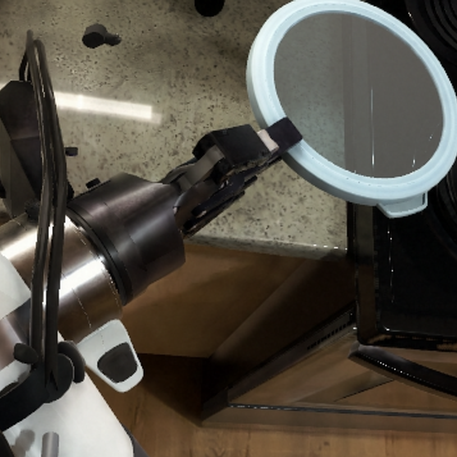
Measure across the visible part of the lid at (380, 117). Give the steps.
Physical size: about 18.5 cm
Opposite edges: (254, 39), (453, 163)
Apparent size = sqrt((453 - 254)^2 + (163 - 39)^2) = 234 px
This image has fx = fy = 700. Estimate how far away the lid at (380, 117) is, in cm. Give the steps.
Distance = focal length * physical size / apparent size = 700 * 18.5 / 234 = 55.3 cm
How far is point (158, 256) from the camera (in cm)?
43.4
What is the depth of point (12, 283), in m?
0.313
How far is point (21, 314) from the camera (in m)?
0.308
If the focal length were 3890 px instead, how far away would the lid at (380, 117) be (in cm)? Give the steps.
Distance = focal length * physical size / apparent size = 3890 * 18.5 / 234 = 307.5 cm
